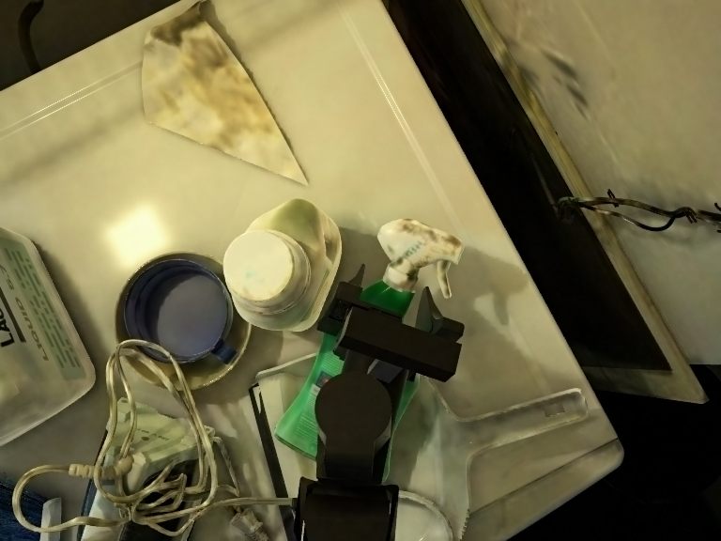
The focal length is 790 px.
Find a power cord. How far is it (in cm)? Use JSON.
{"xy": [248, 521], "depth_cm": 81.5}
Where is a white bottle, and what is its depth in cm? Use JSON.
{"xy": [324, 266], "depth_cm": 73.4}
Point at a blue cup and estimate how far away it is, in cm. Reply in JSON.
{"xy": [193, 303], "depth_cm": 84.7}
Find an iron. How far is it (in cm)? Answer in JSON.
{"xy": [146, 479], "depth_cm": 73.0}
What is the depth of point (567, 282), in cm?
113.3
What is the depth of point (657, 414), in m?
1.34
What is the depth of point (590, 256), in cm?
98.1
